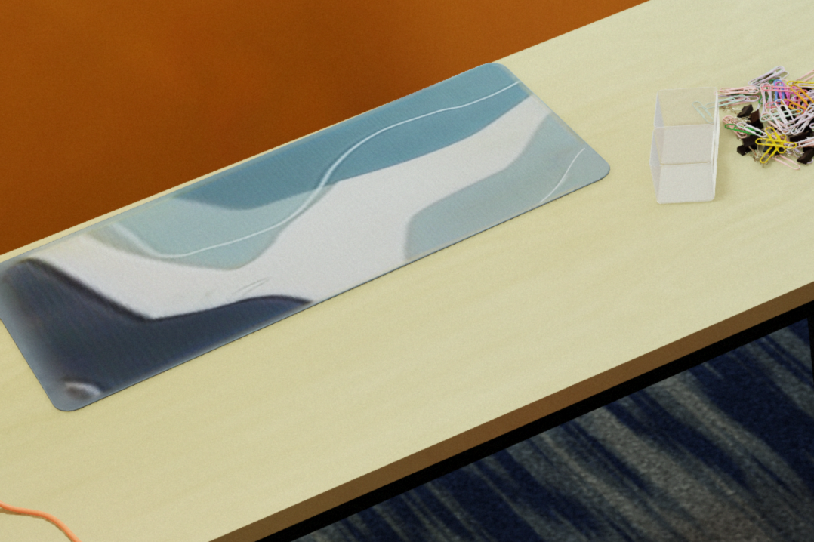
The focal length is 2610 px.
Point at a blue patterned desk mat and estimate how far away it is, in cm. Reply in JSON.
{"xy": [263, 253], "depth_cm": 296.9}
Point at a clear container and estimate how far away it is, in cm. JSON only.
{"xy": [686, 135], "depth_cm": 294.7}
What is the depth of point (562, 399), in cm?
271.9
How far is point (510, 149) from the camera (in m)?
3.048
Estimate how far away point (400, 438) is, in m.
2.691
